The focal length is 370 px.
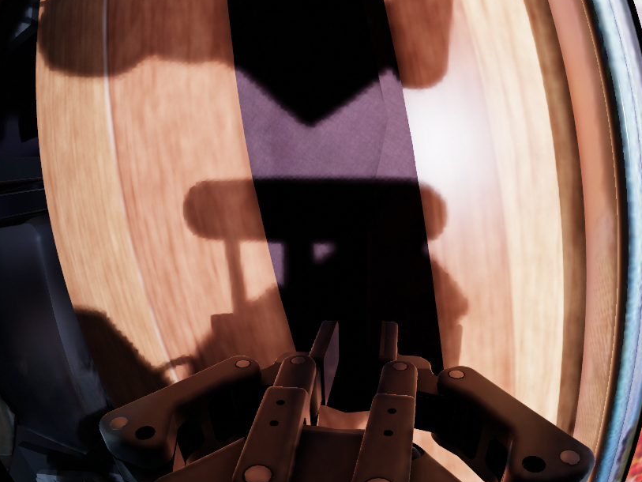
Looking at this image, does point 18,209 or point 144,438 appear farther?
point 18,209

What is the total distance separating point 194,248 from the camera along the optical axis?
20.0cm

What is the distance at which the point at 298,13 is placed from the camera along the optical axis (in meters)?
0.16

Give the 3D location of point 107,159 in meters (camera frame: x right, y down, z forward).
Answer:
(-0.135, -0.051, 0.201)

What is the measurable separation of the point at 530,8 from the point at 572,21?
3.4cm

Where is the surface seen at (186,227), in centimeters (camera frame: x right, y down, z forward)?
(-7.6, -0.8, 19.9)

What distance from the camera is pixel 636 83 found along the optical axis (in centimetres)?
10.5

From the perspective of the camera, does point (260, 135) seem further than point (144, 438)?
Yes

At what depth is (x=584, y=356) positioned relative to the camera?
0.552ft

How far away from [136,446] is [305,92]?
158mm

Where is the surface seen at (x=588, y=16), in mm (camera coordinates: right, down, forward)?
(101, -92, 99)

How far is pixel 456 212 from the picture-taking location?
0.17 m

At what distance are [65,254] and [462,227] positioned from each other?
259mm

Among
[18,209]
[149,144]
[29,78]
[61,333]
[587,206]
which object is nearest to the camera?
[587,206]

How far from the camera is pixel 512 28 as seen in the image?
0.488 ft

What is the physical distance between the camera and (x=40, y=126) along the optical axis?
20.8 centimetres

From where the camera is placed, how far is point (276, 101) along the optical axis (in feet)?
0.56

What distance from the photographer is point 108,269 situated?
21.5cm

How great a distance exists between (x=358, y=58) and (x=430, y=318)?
0.439 ft

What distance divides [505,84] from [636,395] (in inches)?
7.02

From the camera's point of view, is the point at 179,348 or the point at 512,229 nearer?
the point at 512,229

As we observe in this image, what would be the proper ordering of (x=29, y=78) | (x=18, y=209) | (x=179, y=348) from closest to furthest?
1. (x=179, y=348)
2. (x=29, y=78)
3. (x=18, y=209)

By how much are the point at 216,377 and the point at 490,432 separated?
0.280 ft
